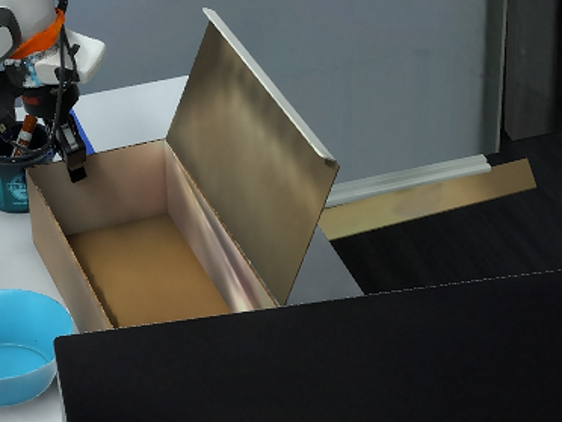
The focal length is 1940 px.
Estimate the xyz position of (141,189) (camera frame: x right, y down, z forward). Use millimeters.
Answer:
(-188, -28, 2606)

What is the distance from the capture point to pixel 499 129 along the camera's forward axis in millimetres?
4163

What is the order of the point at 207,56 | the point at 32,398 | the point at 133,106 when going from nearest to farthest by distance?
the point at 32,398
the point at 207,56
the point at 133,106

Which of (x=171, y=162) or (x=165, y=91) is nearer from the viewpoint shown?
(x=171, y=162)

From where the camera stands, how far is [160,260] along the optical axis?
2549 mm

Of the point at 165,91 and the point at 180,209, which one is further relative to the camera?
the point at 165,91

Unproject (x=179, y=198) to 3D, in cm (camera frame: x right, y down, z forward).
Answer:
(-13.5, -1.6, 257.2)

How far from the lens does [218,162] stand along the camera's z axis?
2439 millimetres

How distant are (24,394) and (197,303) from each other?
28.2 centimetres

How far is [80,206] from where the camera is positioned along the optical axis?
2.58 metres

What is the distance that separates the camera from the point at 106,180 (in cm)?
257.6

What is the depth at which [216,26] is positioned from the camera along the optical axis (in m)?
2.44

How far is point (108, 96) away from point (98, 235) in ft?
1.23

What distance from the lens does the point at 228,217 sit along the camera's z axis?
7.858 ft

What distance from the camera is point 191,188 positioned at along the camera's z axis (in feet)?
8.21

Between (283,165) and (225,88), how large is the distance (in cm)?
19.9

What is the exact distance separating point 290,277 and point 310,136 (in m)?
0.17
